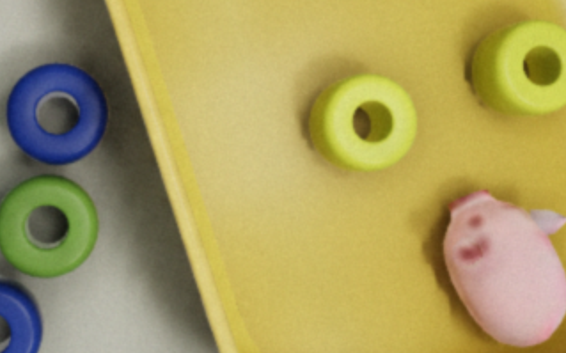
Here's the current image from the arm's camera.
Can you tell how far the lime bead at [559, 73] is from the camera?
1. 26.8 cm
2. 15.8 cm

1.

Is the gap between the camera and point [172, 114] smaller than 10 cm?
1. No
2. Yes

1.

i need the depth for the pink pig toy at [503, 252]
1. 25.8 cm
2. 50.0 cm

1.

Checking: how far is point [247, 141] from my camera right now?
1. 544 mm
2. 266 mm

2.

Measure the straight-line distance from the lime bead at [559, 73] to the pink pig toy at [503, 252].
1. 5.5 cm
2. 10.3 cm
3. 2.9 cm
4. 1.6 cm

1.

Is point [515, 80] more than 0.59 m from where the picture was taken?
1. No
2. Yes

1.

